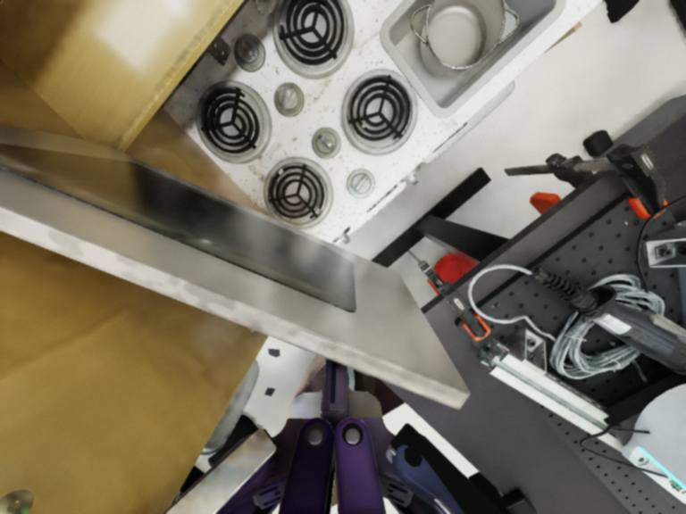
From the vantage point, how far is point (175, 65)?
0.705 feet

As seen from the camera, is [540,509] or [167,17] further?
[540,509]

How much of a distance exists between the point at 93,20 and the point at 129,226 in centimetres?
23.9

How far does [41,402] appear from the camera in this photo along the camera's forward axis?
105 millimetres

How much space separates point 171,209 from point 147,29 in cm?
18.6

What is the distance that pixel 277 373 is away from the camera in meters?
1.263

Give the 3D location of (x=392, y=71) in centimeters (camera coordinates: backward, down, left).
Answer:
(-41.2, -30.9, -8.3)

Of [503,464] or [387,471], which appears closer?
[387,471]

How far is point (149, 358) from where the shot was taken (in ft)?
0.492

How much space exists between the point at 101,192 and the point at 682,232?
1.932 feet

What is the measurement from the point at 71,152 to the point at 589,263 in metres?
0.564

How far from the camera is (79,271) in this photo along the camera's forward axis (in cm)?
15.2

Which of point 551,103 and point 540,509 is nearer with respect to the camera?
point 540,509

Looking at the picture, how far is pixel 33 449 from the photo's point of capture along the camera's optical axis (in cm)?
9.6

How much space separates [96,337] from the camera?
136mm

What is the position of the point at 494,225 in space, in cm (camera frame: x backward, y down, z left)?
(-104.1, -13.4, -63.8)

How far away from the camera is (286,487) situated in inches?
2.68
